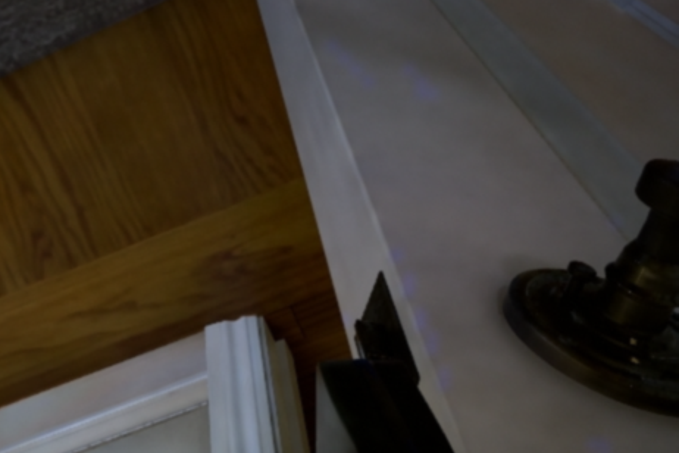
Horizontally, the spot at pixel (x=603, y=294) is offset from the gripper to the right.
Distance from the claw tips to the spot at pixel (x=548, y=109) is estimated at 17.1 inches.
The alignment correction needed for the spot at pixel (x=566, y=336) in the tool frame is 3.2 inches to the right and 1.4 inches down.
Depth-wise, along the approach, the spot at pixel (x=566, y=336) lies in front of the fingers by 4.8 inches.
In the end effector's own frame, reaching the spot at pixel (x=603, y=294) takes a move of 3.7 inches to the right, 1.1 inches down and 5.2 inches forward.
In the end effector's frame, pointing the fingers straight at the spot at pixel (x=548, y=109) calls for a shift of 6.8 inches to the right and 0.8 inches down.
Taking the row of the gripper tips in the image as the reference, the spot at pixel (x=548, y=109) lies above it.
